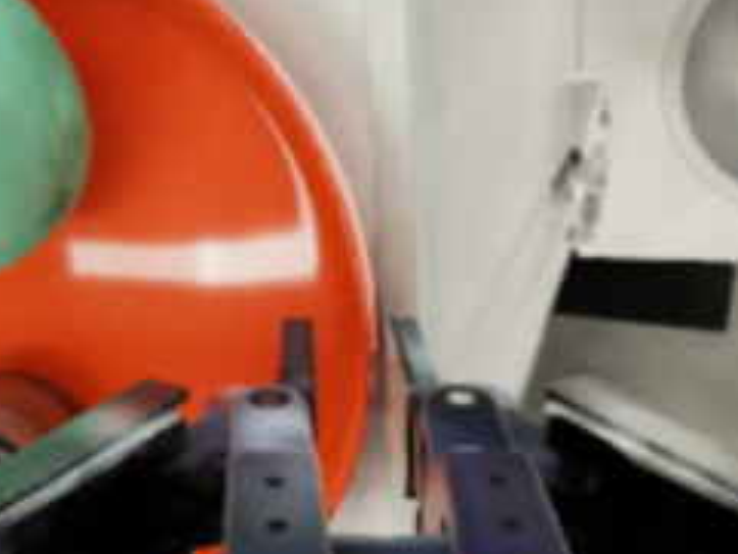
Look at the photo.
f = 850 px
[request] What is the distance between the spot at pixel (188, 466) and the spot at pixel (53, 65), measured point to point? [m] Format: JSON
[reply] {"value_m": 0.093}
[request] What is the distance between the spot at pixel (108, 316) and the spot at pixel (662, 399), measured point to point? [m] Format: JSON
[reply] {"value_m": 0.928}
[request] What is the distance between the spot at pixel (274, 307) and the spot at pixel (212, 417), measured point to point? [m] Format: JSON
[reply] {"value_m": 0.062}
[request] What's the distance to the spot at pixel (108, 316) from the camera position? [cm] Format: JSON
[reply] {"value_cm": 21.2}
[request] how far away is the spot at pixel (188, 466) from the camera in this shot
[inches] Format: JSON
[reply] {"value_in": 4.9}
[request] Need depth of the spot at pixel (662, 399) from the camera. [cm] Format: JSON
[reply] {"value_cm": 103.4}
